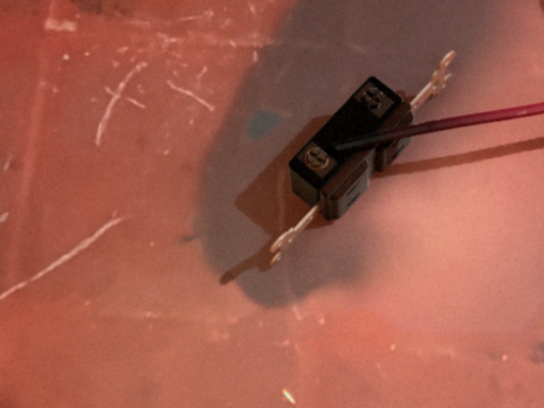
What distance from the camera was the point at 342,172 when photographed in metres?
0.544

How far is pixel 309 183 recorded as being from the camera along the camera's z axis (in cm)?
54.4

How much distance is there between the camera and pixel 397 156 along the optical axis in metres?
0.572

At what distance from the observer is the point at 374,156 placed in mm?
556

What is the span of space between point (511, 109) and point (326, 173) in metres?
0.072

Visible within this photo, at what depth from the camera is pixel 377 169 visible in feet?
1.866

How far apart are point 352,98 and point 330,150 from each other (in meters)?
0.023

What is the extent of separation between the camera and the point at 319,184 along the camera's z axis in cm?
54.3

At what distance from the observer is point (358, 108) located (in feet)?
1.810

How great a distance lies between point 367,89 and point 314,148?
3.2cm

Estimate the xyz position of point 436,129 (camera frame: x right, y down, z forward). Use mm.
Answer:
(61, -28, 541)

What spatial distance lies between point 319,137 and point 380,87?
0.030 meters

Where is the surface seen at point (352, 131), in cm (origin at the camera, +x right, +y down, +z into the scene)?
(3.0, -2.7, 54.9)

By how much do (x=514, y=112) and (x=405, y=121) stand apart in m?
0.041

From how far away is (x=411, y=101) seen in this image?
56.2 cm

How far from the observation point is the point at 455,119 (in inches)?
21.26

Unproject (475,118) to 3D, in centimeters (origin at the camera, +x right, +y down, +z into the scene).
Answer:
(7.5, -3.1, 54.0)

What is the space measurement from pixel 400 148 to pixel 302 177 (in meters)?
0.046
